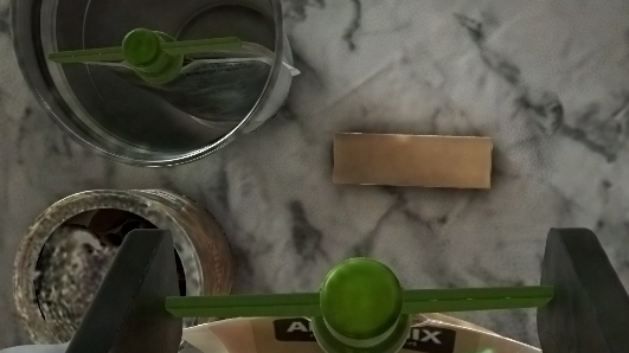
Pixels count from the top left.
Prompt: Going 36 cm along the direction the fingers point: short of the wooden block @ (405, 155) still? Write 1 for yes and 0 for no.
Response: 0

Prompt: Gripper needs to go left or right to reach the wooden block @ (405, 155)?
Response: right

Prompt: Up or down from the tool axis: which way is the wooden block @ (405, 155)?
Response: down

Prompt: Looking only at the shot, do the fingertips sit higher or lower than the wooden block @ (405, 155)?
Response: lower

